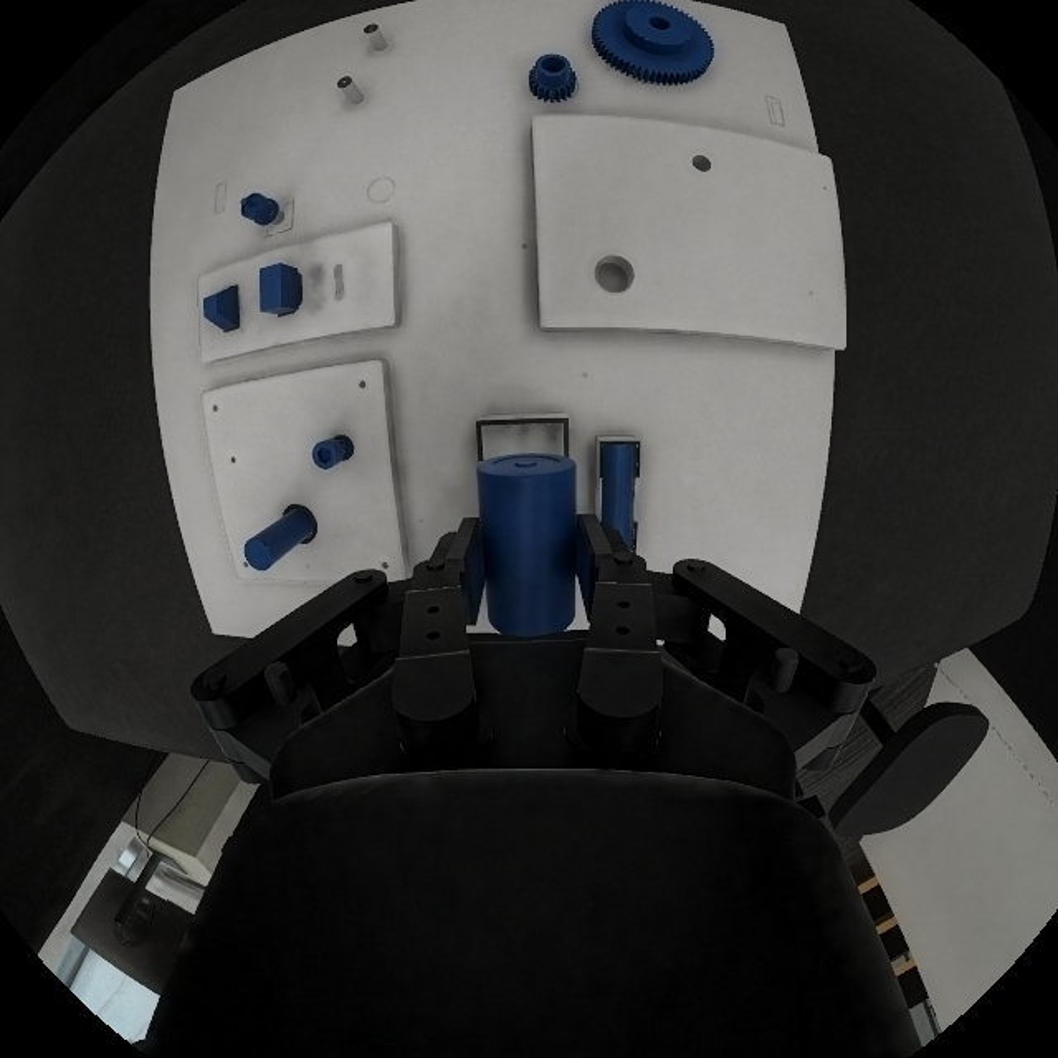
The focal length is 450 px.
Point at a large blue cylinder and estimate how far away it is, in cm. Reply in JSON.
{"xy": [521, 528], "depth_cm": 13.7}
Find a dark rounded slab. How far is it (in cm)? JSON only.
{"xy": [867, 800], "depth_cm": 73.1}
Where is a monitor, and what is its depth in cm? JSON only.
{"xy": [151, 865], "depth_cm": 81.4}
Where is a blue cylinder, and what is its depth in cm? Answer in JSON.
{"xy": [298, 526], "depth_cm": 20.0}
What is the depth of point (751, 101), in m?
0.135
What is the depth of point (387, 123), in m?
0.149
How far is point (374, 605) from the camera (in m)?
0.105
